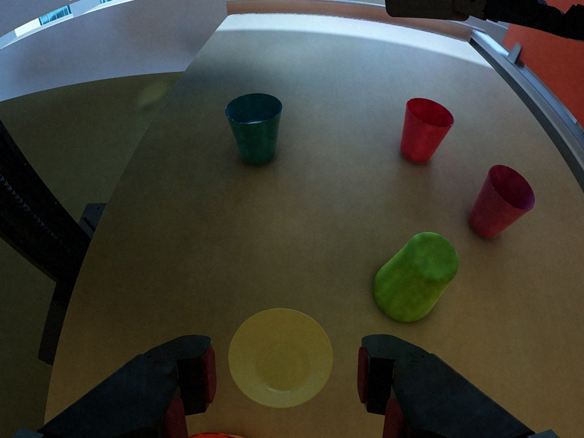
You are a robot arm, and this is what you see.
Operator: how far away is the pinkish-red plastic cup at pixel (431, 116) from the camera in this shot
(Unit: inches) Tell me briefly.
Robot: About 16.3 inches from the camera.
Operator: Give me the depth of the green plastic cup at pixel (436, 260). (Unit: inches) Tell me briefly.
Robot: About 9.5 inches from the camera.
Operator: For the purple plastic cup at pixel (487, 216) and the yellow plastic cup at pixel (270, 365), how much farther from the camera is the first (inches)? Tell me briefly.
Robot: The gap is 2.3 inches.
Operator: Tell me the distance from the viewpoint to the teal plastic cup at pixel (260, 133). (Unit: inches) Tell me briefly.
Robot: 14.4 inches.
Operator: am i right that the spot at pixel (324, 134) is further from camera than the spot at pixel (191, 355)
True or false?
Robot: true
